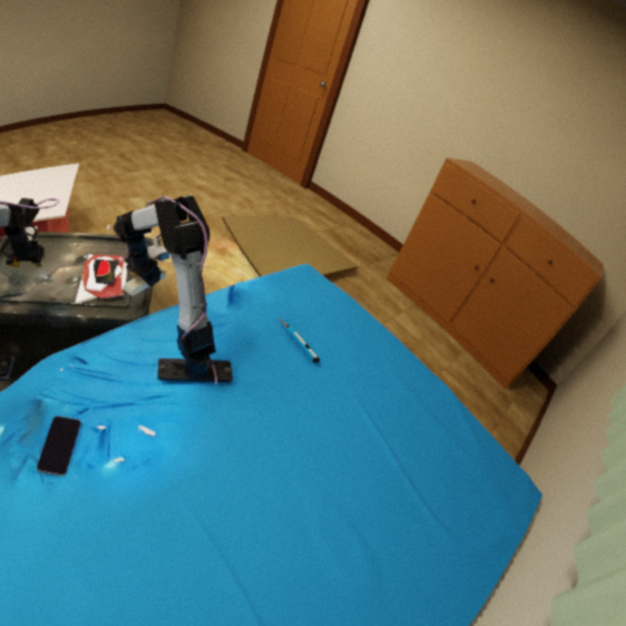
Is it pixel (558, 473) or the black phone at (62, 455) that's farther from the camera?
pixel (558, 473)
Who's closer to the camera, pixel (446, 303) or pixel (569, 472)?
pixel (569, 472)
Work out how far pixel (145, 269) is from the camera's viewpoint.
1.10 metres
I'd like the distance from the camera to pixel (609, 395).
1.35 metres
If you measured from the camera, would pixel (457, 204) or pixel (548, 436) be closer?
pixel (548, 436)
